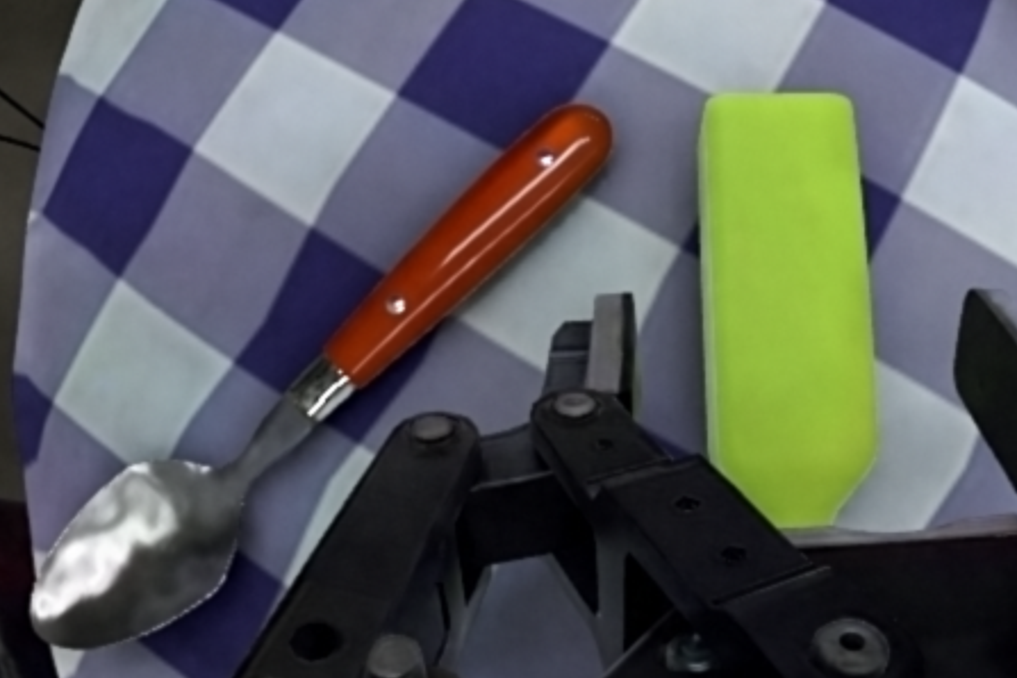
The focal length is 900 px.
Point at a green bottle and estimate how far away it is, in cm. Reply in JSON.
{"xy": [801, 367], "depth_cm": 17.7}
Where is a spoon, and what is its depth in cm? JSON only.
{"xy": [83, 604], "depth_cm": 18.8}
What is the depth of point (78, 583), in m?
0.190
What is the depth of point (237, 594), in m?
0.204
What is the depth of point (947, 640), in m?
0.076
